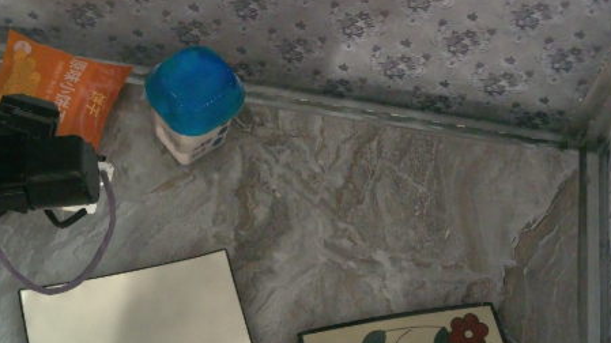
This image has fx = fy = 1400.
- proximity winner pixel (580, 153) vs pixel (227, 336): pixel (227, 336)
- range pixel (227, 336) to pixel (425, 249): 0.24 m
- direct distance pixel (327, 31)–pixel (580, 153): 0.33 m
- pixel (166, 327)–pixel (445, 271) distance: 0.30 m
